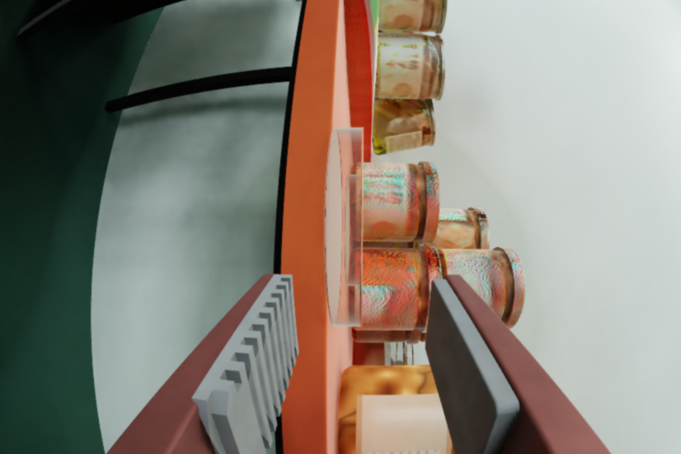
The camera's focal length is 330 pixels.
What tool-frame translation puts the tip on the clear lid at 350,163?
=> 4 mm left / 32 mm up / 44 mm forward.
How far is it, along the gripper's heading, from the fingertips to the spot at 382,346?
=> Approximately 314 mm.
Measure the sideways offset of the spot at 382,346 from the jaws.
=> 28 mm right.
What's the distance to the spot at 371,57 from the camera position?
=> Approximately 207 mm.
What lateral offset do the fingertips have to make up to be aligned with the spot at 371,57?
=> 7 mm right.
